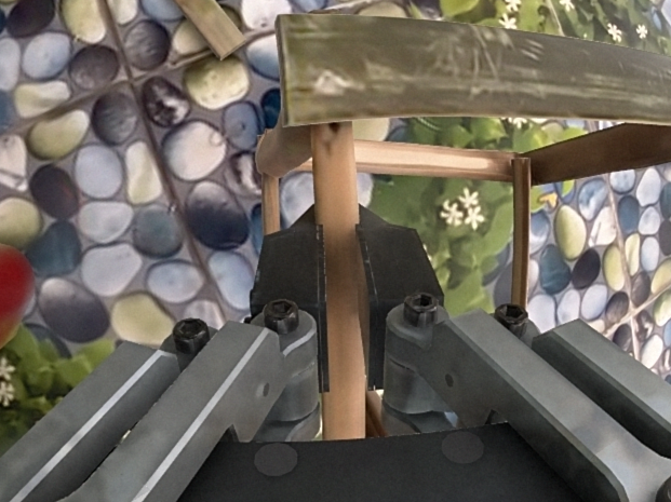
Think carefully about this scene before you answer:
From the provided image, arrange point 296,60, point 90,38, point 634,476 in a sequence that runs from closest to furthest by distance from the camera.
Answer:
point 634,476, point 296,60, point 90,38

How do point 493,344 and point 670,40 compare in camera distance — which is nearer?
point 493,344

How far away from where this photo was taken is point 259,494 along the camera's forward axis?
0.146 feet

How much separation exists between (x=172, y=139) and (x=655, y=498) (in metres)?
0.366

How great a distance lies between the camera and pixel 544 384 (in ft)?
0.157

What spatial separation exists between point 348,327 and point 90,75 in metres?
0.323

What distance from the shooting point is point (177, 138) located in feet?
1.147

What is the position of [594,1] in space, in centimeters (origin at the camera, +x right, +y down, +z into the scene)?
(29.5, -26.7, 44.2)

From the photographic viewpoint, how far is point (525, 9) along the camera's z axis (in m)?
0.418

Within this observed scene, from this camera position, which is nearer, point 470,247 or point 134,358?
point 134,358

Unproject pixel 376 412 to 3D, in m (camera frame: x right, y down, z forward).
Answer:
(0.011, 0.043, 0.124)

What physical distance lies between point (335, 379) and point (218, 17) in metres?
0.315

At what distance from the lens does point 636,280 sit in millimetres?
502

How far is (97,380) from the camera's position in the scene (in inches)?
1.94

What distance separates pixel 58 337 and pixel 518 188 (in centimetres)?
38.1

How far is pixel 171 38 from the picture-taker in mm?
337

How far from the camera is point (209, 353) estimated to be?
2.14 inches
